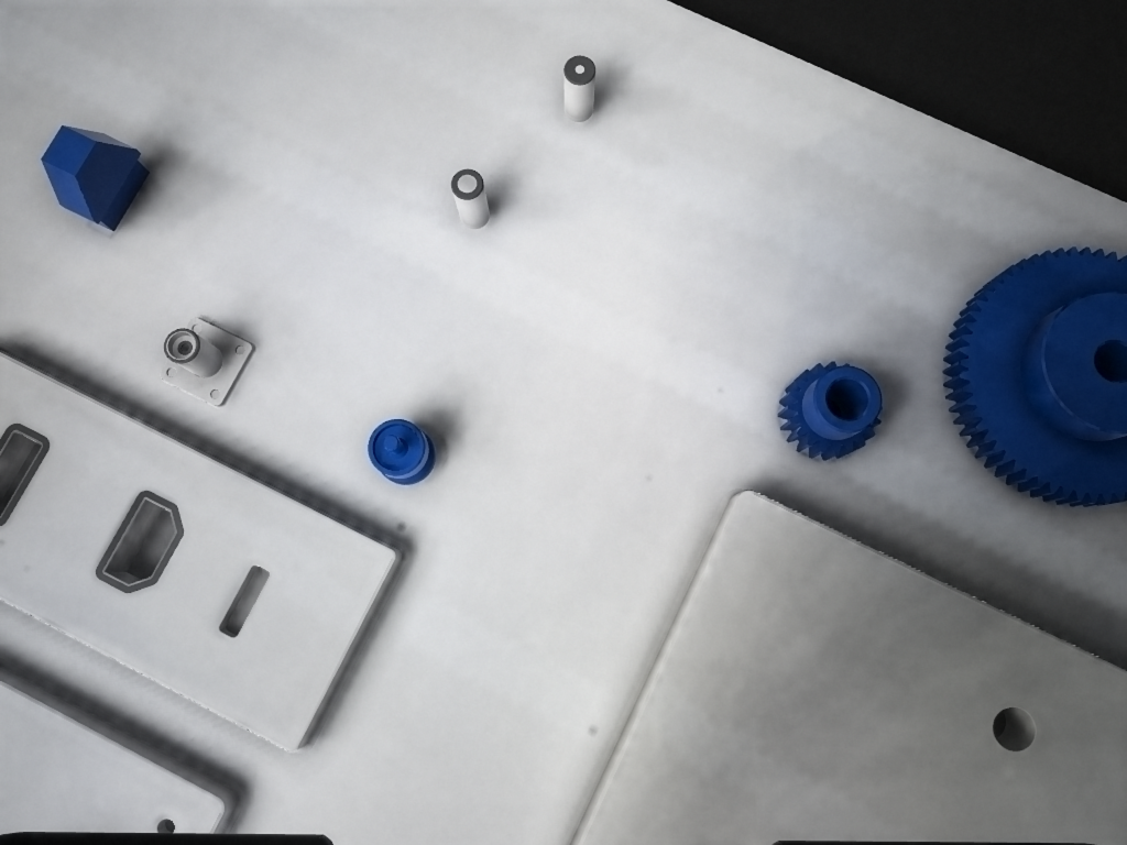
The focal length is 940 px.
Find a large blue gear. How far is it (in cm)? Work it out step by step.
Position in the image: (1070, 432)
Endpoints: (1034, 254), (1034, 497)
Apparent span = 497 - 254 = 243 px
Real span ~ 5.9 cm
Depth = focal length * real span / apparent span = 940 * 5.9 / 243 = 22.8 cm
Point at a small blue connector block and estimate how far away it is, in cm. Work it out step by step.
Position in the image: (79, 180)
Endpoints: (72, 211), (109, 136)
Apparent span = sqrt((109 - 72)**2 + (211 - 136)**2) = 84 px
Real span ~ 2.0 cm
Depth = focal length * real span / apparent span = 940 * 2.0 / 84 = 22.4 cm
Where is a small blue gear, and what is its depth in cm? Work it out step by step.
Position in the image: (810, 397)
Endpoints: (797, 377), (864, 444)
Apparent span = sqrt((864 - 797)**2 + (444 - 377)**2) = 95 px
Real span ~ 2.3 cm
Depth = focal length * real span / apparent span = 940 * 2.3 / 95 = 22.8 cm
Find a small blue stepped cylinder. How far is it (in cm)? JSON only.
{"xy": [395, 443], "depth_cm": 20.9}
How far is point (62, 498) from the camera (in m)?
0.221
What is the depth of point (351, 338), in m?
0.236
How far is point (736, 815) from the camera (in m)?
0.203
